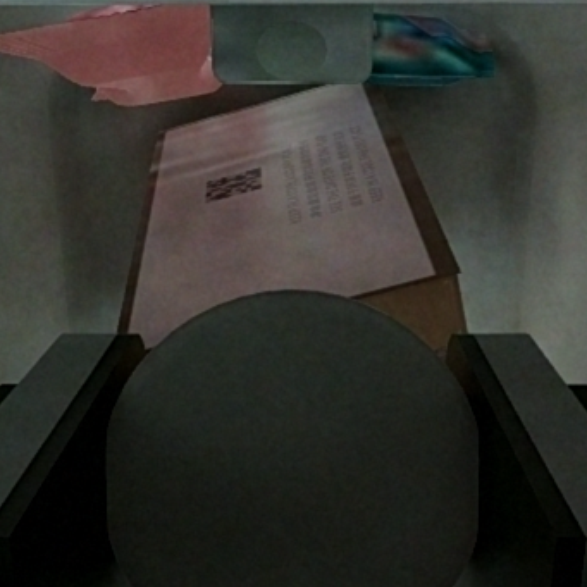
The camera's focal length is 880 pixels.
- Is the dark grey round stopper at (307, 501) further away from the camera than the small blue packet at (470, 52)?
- Nope
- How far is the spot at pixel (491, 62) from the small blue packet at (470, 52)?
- Approximately 0.2 in
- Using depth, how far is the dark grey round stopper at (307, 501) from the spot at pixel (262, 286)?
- Approximately 3.4 in
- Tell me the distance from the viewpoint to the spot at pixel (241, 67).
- Approximately 3.5 in
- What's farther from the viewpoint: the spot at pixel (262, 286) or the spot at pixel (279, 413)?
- The spot at pixel (262, 286)
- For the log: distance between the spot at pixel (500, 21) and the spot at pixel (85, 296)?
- Approximately 5.3 in
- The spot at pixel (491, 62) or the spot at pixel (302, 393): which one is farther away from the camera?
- The spot at pixel (491, 62)
